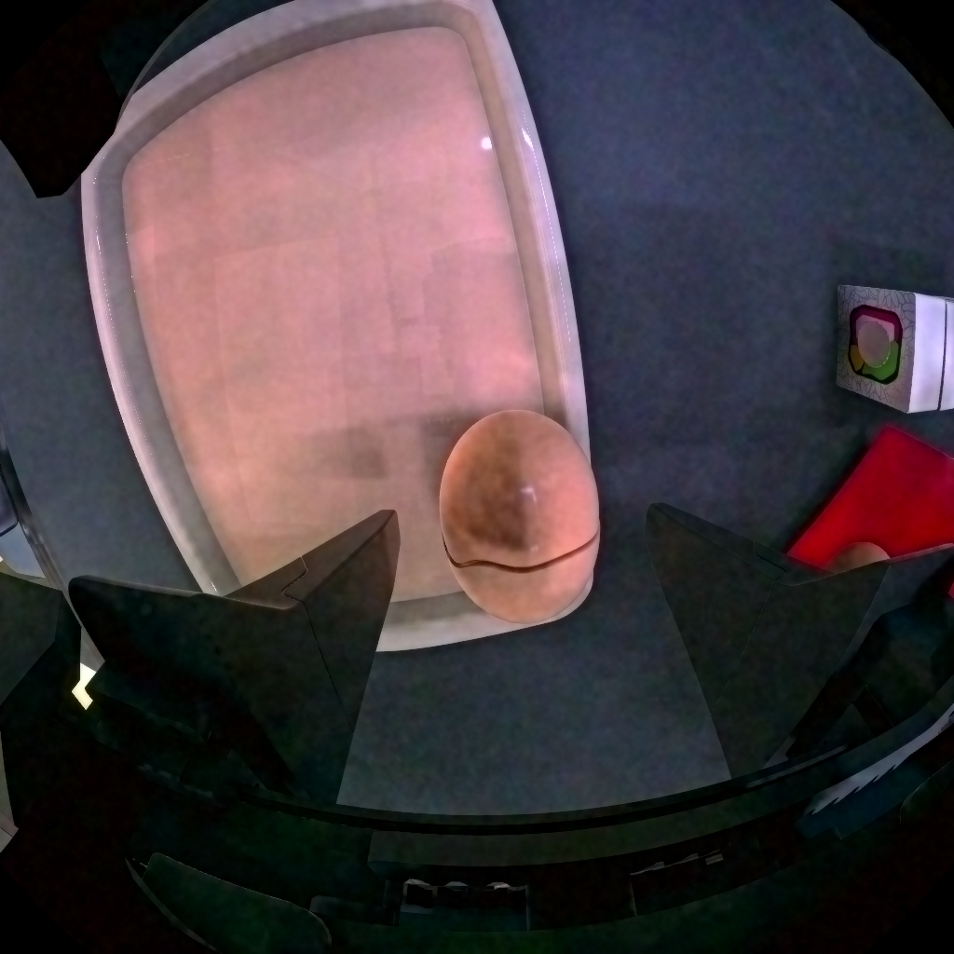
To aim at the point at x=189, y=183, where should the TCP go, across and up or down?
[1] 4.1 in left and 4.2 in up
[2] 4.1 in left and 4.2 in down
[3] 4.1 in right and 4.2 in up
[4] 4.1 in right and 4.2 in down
[1] 4.1 in left and 4.2 in up

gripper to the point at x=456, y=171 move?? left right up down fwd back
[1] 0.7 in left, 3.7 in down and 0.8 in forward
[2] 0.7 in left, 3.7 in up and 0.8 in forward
[2] 0.7 in left, 3.7 in up and 0.8 in forward

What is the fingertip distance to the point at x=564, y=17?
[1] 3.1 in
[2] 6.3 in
[2] 6.3 in

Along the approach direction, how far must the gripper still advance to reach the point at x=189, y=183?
0.8 in

